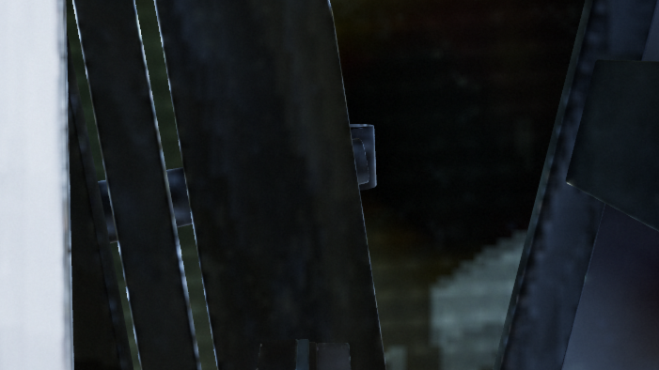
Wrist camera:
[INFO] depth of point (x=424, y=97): 75 cm
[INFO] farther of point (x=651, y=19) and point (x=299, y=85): Point (x=651, y=19)
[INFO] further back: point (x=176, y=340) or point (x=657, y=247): Point (x=657, y=247)
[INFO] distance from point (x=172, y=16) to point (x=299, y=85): 5 cm
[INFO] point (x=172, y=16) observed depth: 30 cm
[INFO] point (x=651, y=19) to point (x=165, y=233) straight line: 46 cm
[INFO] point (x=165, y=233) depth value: 30 cm
